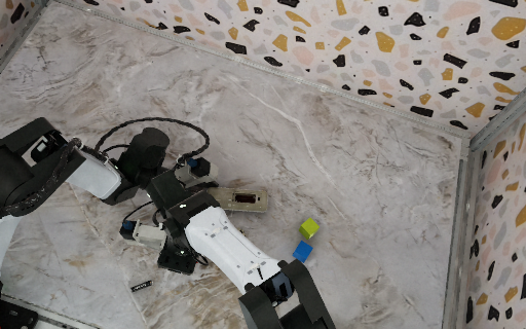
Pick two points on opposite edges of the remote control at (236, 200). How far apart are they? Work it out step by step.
Actual size ≈ 4.7 cm
Endpoints: (236, 210), (237, 189)
Size in pixels = √((237 - 236)² + (210 - 189)²) = 21 px
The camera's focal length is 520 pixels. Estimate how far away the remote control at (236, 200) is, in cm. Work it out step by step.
Depth = focal length × actual size / size in pixels = 520 × 4.7 / 21 = 116.4 cm
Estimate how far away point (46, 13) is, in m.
1.32
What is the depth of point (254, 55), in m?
1.34
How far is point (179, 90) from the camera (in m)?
1.26
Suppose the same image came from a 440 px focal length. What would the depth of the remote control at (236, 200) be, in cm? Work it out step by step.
Depth = focal length × actual size / size in pixels = 440 × 4.7 / 21 = 98.5 cm
